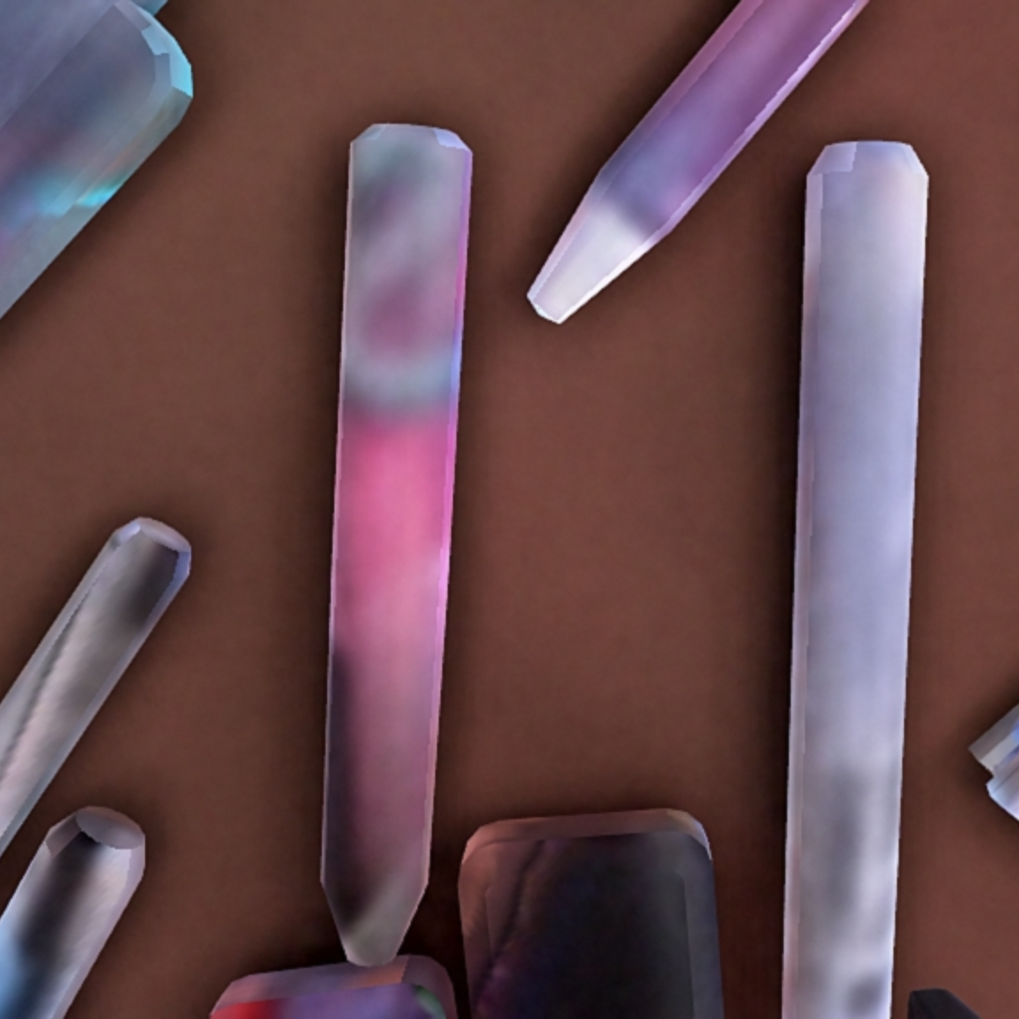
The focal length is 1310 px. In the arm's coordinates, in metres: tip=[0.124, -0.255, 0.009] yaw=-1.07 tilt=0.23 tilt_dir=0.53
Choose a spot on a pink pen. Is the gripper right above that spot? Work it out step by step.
Pink pen: at (407, 492)
Where the gripper would land: (617, 965)
Gap right in the picture ≈ -0.017 m
Gap up in the picture ≈ 0.047 m
Picture right, in the arm's axes = (cos(yaw), sin(yaw)) = (cos(-1.07), sin(-1.07)) = (0.480, -0.877)
Picture up, in the arm's axes = (-sin(yaw), cos(yaw)) = (0.877, 0.480)
Move = gap right × picture right + gap up × picture up = -0.017 × (0.480, -0.877) + 0.047 × (0.877, 0.480) = (0.033, 0.037) m
Goal = tip + move = (0.124, -0.255) + (0.033, 0.037) = (0.157, -0.218) m
Length of the move = √(0.033² + 0.037²) = 0.050 m
Lined up (within 0.02 m)? 0.050 ≥ 0.02, so no
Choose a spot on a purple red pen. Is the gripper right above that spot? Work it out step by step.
Purple red pen: at (720, 103)
Where the gripper would land: (617, 965)
Gap right in the picture ≈ 0.013 m
Gap up in the picture ≈ 0.081 m
Picture right, in the arm's axes = (cos(yaw), sin(yaw)) = (cos(-1.07), sin(-1.07)) = (0.480, -0.877)
Picture up, in the arm's axes = (-sin(yaw), cos(yaw)) = (0.877, 0.480)
Move = gap right × picture right + gap up × picture up = 0.013 × (0.480, -0.877) + 0.081 × (0.877, 0.480) = (0.077, 0.027) m
Goal = tip + move = (0.124, -0.255) + (0.077, 0.027) = (0.201, -0.228) m
Length of the move = √(0.077² + 0.027²) = 0.082 m
Lined up (within 0.02 m)? 0.082 ≥ 0.02, so no
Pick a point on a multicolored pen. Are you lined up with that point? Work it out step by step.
Multicolored pen: at (48, 917)
Where the gripper would land: (617, 965)
Gap right in the picture ≈ -0.055 m
Gap up in the picture ≈ 0.007 m
Picture right, in the arm's axes = (cos(yaw), sin(yaw)) = (cos(-1.07), sin(-1.07)) = (0.480, -0.877)
Picture up, in the arm's axes = (-sin(yaw), cos(yaw)) = (0.877, 0.480)
Move = gap right × picture right + gap up × picture up = -0.055 × (0.480, -0.877) + 0.007 × (0.877, 0.480) = (-0.020, 0.052) m
Goal = tip + move = (0.124, -0.255) + (-0.020, 0.052) = (0.104, -0.203) m
Length of the move = √((-0.020)² + 0.052²) = 0.056 m
Lined up (within 0.02 m)? 0.056 ≥ 0.02, so no
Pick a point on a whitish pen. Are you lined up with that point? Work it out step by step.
Whitish pen: at (853, 683)
Where the gripper would land: (617, 965)
Gap right in the picture ≈ 0.024 m
Gap up in the picture ≈ 0.027 m
Picture right, in the arm's axes = (cos(yaw), sin(yaw)) = (cos(-1.07), sin(-1.07)) = (0.480, -0.877)
Picture up, in the arm's axes = (-sin(yaw), cos(yaw)) = (0.877, 0.480)
Move = gap right × picture right + gap up × picture up = 0.024 × (0.480, -0.877) + 0.027 × (0.877, 0.480) = (0.035, -0.008) m
Goal = tip + move = (0.124, -0.255) + (0.035, -0.008) = (0.159, -0.263) m
Length of the move = √(0.035² + (-0.008)²) = 0.036 m
Lined up (within 0.02 m)? 0.036 ≥ 0.02, so no
